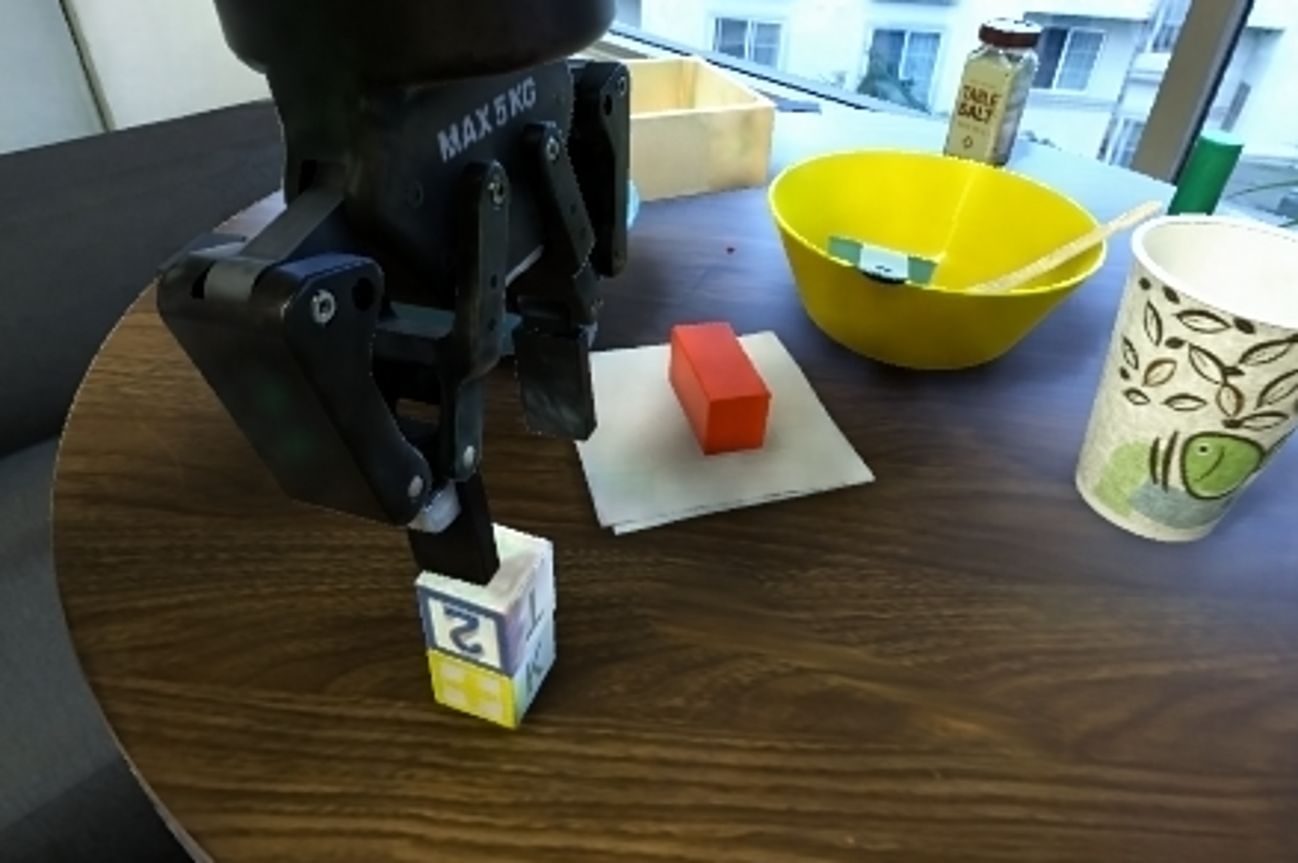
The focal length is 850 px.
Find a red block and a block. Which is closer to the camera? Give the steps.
Red block: at (714, 397), depth ≈ 36.2 cm
Block: at (492, 701), depth ≈ 26.5 cm
Depths: 26.5 < 36.2
Answer: block
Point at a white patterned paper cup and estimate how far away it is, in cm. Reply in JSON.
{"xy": [1243, 373], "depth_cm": 29.6}
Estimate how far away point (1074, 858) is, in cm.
24.8
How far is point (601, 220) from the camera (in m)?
0.24
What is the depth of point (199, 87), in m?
1.72
